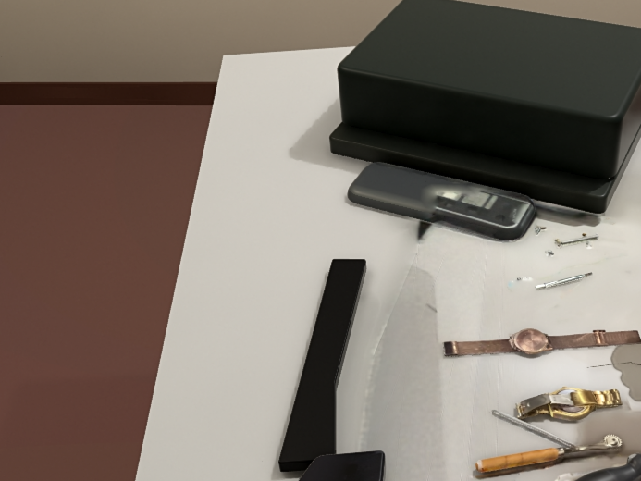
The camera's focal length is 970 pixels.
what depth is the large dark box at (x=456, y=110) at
The z-distance from the camera to the large dark box at (x=456, y=110) is 4.4 feet.
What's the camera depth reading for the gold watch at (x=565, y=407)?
Along the camera's viewing axis, the gold watch at (x=565, y=407) is 3.4 feet out.
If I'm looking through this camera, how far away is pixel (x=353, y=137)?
The camera is separated from pixel (x=353, y=137) by 4.7 feet.
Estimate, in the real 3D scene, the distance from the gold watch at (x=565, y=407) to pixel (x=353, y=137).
The gold watch at (x=565, y=407) and pixel (x=353, y=137) are 1.8 feet apart.
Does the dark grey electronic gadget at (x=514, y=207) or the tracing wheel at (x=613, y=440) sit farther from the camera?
Given the dark grey electronic gadget at (x=514, y=207) and the tracing wheel at (x=613, y=440), the farther one from the lens is the dark grey electronic gadget.
